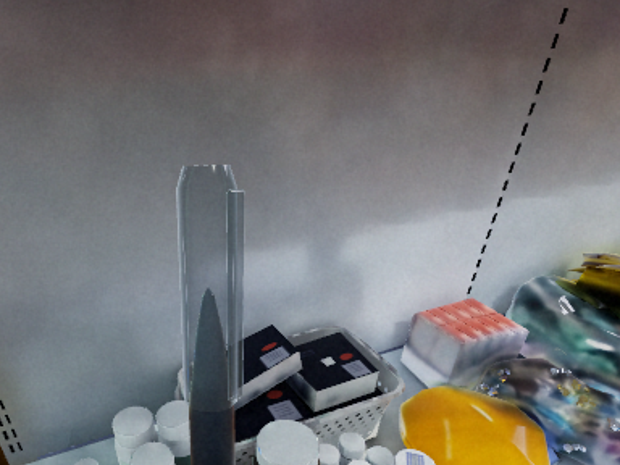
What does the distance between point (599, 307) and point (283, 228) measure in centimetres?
49.4

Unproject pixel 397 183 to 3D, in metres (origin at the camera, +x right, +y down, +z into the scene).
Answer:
(0.093, -0.049, 0.583)

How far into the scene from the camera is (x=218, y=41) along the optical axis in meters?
0.405

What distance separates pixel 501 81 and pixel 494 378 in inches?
14.05

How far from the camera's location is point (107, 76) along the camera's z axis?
0.359m

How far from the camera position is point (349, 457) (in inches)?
17.68

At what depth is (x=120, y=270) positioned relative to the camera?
16.33 inches

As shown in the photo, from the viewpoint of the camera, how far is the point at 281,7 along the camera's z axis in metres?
0.429

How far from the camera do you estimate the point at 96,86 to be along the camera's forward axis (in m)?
0.356

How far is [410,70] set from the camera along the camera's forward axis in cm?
53.3

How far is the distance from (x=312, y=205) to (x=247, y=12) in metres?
0.202

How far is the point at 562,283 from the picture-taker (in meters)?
0.770

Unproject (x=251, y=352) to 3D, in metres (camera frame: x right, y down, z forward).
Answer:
(-0.072, 0.143, 0.483)

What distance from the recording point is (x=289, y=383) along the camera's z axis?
0.506 metres

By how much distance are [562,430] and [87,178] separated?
23.16 inches

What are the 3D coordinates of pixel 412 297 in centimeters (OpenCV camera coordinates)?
(14.0, 10.8, 68.6)

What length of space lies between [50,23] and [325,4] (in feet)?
0.791
